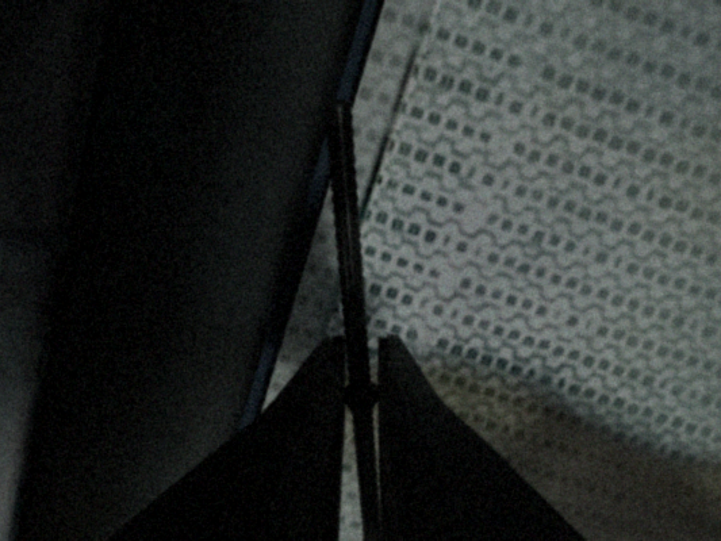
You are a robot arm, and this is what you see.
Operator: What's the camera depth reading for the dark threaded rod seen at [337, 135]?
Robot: about 0.07 m
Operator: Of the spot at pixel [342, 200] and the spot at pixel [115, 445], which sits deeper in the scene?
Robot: the spot at pixel [115, 445]
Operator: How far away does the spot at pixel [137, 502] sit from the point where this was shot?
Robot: about 0.13 m
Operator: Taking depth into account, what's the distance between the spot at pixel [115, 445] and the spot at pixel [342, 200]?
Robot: about 0.08 m
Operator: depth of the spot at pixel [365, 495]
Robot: about 0.10 m
